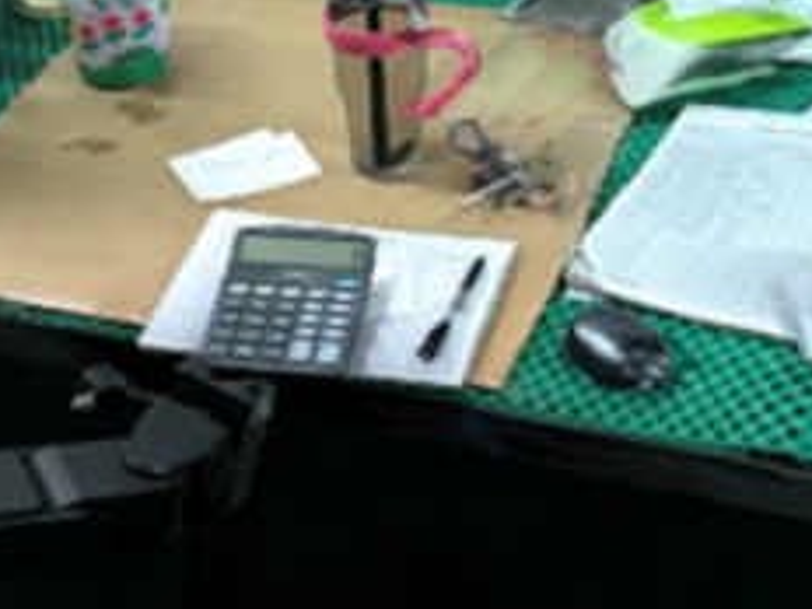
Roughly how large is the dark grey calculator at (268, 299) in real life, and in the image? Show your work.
True size ~ 12.2 cm
Edges: (217, 291), (363, 315)
Size in pixels = sqrt((363 - 217)**2 + (315 - 291)**2) = 148 px
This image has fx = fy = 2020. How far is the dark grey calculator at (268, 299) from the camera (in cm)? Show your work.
Depth = focal length * true size / size in pixels = 2020 * 12.2 / 148 = 166.5 cm
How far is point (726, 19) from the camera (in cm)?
190.8
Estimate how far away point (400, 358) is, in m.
1.57
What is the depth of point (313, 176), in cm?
182.3
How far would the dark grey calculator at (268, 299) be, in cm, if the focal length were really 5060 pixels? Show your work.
Depth = focal length * true size / size in pixels = 5060 * 12.2 / 148 = 417.1 cm
